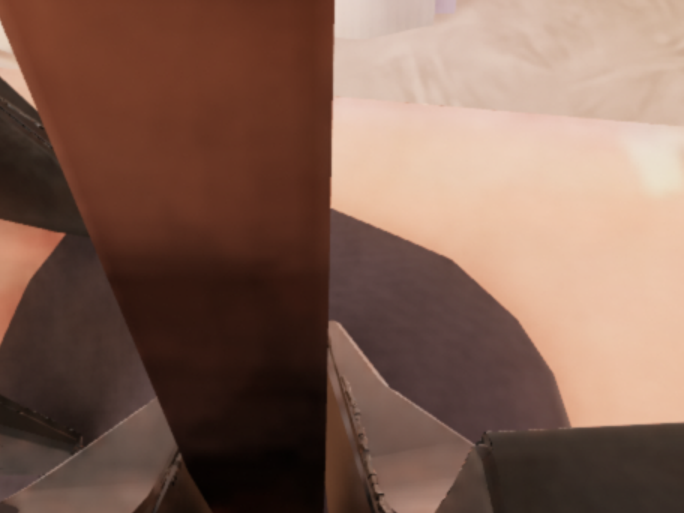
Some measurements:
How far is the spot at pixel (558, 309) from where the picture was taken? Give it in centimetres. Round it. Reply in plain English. The spot at pixel (558, 309) has a depth from the camera of 18 centimeters.
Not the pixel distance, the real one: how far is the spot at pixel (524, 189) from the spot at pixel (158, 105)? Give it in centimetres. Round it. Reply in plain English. The spot at pixel (524, 189) and the spot at pixel (158, 105) are 16 centimeters apart.
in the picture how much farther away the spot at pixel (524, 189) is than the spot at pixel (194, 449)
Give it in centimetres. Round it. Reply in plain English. Behind the spot at pixel (194, 449), at a greater camera distance, sits the spot at pixel (524, 189), by 11 centimeters.
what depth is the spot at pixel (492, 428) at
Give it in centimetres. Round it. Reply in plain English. Looking through the camera, the spot at pixel (492, 428) is about 17 centimeters away.
